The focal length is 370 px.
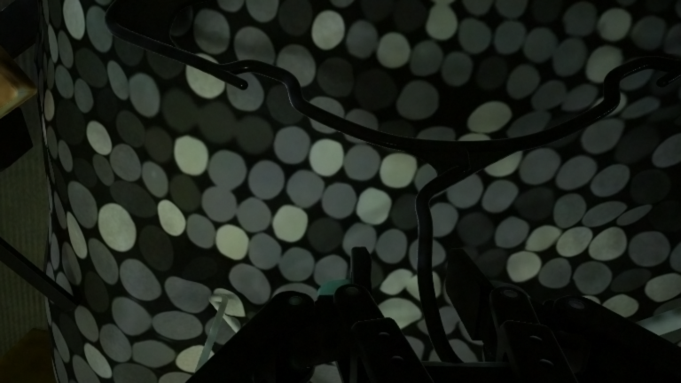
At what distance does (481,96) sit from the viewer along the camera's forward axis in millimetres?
249

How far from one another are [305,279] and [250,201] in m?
0.081

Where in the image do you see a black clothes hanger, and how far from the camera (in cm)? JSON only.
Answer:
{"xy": [467, 160], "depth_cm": 18.1}

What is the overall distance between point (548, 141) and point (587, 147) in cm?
12.5

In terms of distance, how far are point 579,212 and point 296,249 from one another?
0.234 m

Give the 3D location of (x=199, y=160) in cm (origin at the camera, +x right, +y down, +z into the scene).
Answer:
(-10.9, -2.4, 28.4)

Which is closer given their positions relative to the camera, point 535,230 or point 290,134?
point 290,134

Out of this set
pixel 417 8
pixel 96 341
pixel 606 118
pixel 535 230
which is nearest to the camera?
pixel 417 8

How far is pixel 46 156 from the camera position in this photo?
1.301ft

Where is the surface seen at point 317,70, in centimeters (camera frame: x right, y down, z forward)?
(-1.6, -8.4, 25.4)

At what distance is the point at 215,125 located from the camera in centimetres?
27.6

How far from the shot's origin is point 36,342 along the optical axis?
4.179ft

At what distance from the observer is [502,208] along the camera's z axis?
30.4 cm

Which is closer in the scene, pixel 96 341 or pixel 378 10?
pixel 378 10

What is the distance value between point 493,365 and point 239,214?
0.782 feet

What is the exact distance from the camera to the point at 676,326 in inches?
5.48

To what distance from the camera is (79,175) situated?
325 mm

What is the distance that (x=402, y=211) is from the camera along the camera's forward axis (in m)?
0.302
